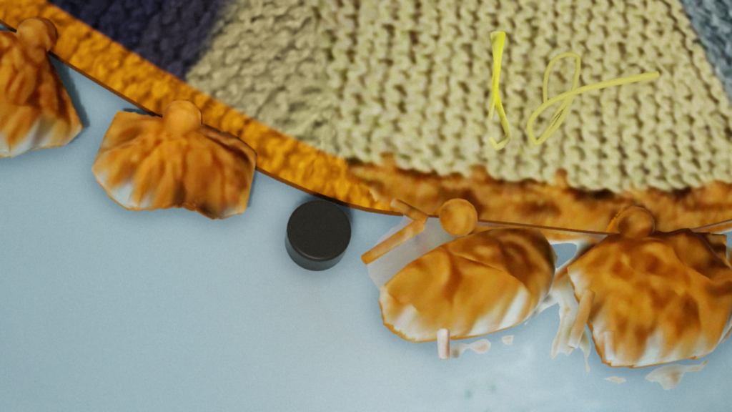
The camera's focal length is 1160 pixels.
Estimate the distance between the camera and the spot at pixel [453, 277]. 28.5 cm
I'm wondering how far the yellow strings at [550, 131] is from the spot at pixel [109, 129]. 11.3 cm
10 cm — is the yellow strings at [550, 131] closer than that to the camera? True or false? false
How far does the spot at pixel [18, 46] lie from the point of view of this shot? 29.2 cm
